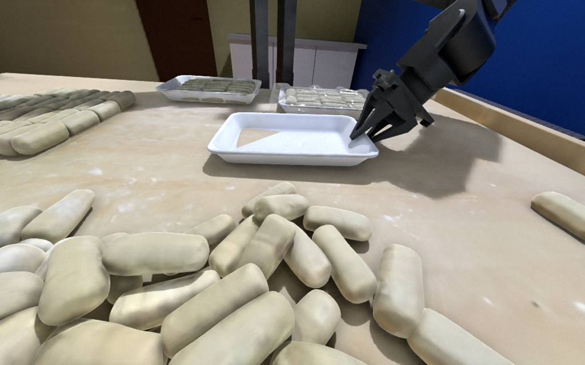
<question>Estimate the camera's range to the white foam tray @ (x=321, y=131).
[1] 733 mm
[2] 404 mm</question>
<answer>2</answer>
<question>the depth at pixel (x=308, y=190)?
[1] 62 mm
[2] 126 mm
[3] 259 mm
[4] 30 mm</question>
<answer>3</answer>
<question>What's the difference between how far pixel (x=569, y=249) is and how far the dough roll @ (x=397, y=312) is from the camera?
[1] 80 mm
[2] 173 mm
[3] 37 mm
[4] 374 mm</question>
<answer>1</answer>
<question>Need depth of pixel (x=381, y=117) from the camera.
[1] 32 mm
[2] 299 mm
[3] 142 mm
[4] 68 mm</question>
<answer>2</answer>
<question>In three-dimensional space, how far apart are the dough roll @ (x=397, y=312) and the white foam tray @ (x=321, y=131)?
[1] 218 mm
[2] 143 mm
[3] 505 mm
[4] 332 mm</question>
<answer>4</answer>
